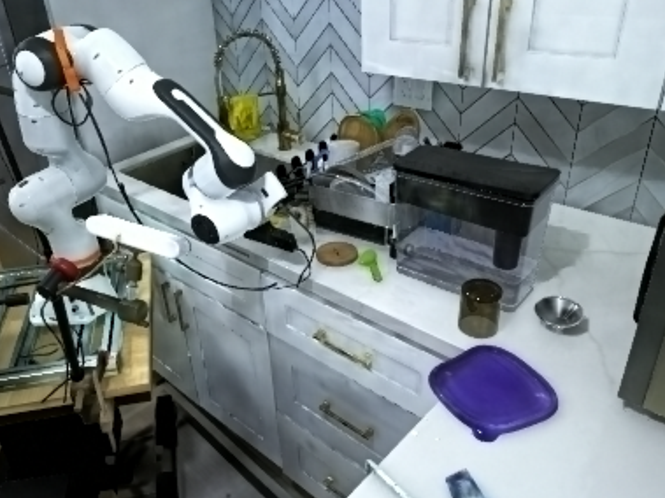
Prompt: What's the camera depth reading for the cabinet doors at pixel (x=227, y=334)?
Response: 167.9 centimeters

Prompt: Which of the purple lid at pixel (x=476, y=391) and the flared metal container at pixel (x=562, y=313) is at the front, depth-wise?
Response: The purple lid

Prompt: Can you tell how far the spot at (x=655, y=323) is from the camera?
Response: 85.0 centimeters

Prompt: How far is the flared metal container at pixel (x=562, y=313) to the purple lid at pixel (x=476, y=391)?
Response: 26.8 centimeters

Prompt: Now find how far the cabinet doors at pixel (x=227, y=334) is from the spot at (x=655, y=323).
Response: 112.8 centimeters

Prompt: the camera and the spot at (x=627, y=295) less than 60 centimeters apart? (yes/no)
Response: No

